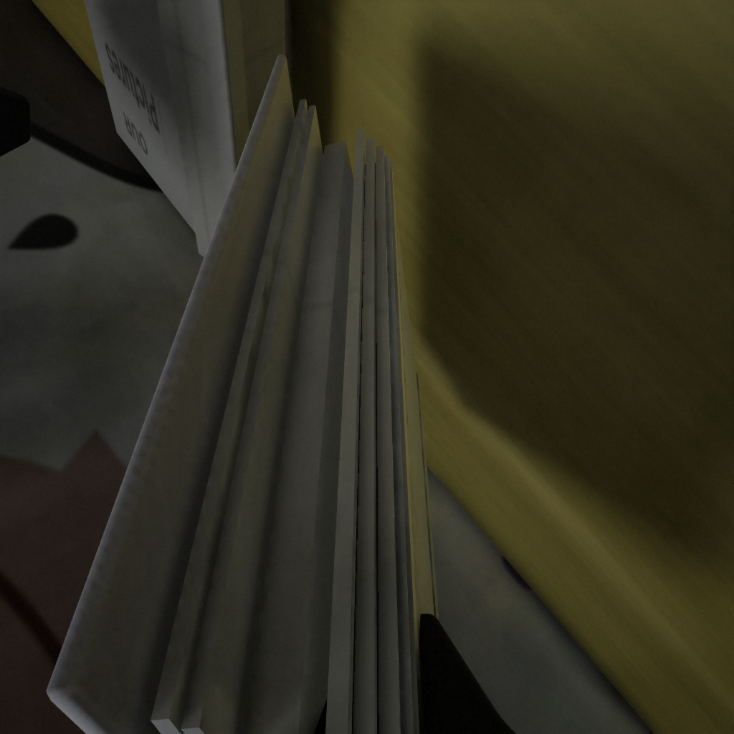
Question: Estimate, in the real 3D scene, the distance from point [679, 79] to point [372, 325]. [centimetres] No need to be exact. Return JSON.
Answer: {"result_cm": 10}

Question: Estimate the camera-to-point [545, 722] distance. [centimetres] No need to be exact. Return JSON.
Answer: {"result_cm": 28}

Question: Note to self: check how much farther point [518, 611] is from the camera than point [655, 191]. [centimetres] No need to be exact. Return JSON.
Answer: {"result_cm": 14}

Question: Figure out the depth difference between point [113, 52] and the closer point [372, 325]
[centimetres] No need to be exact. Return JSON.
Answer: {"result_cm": 16}

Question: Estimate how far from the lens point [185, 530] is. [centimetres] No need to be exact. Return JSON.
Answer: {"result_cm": 7}

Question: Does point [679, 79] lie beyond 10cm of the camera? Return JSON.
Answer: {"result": true}

